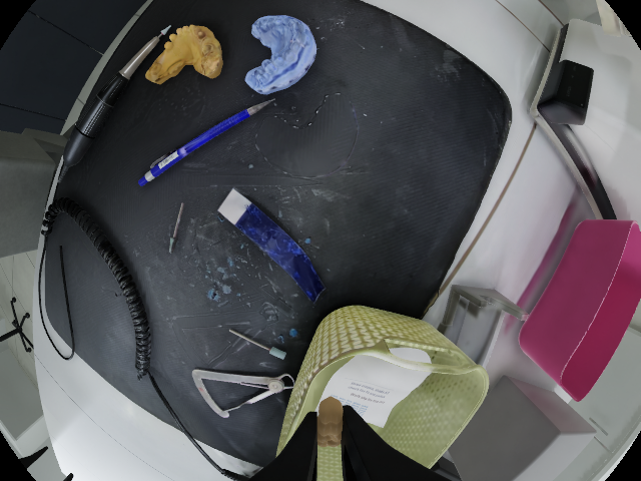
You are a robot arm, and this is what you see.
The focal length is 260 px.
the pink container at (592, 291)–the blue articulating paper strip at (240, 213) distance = 31cm
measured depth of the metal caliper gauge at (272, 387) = 20cm
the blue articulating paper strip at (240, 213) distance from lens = 18cm
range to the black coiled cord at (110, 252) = 18cm
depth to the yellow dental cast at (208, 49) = 15cm
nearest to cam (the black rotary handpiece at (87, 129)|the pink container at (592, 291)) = The pink container
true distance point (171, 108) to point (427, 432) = 34cm
